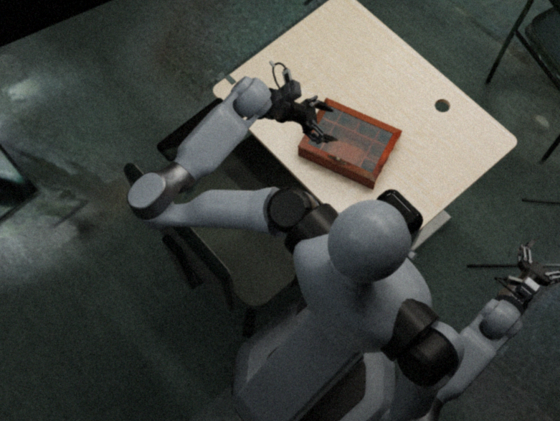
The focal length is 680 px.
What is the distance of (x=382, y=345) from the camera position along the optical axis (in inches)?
53.40

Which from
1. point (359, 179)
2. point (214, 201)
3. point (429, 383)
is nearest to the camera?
point (429, 383)

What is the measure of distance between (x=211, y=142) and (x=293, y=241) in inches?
13.51

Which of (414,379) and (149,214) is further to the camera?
(149,214)

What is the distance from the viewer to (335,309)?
135.6 cm

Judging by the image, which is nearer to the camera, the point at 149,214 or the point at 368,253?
the point at 368,253

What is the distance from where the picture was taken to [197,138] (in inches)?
63.02

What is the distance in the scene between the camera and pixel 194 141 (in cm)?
159.9

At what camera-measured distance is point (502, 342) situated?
64.48 inches

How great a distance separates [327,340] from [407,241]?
2.175 ft

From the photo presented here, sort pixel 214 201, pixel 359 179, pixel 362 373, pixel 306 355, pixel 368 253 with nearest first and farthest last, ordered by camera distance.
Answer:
pixel 368 253 → pixel 214 201 → pixel 306 355 → pixel 359 179 → pixel 362 373

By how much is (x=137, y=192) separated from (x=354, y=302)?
580mm

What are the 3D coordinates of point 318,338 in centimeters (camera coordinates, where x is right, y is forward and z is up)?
(10.2, 176.7, -33.5)

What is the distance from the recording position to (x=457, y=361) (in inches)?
53.44

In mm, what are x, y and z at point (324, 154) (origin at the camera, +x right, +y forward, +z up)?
(134, 2072, 170)

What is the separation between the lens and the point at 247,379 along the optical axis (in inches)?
88.50

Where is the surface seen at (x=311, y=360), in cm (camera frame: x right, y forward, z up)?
(8.4, 178.9, -39.7)

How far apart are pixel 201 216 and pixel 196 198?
4.5 centimetres

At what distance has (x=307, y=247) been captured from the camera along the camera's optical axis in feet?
4.595

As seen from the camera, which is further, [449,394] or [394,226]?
[449,394]

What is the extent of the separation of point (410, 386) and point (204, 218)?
1.882 ft

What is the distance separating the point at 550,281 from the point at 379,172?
575 millimetres

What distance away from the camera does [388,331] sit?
1.338 metres
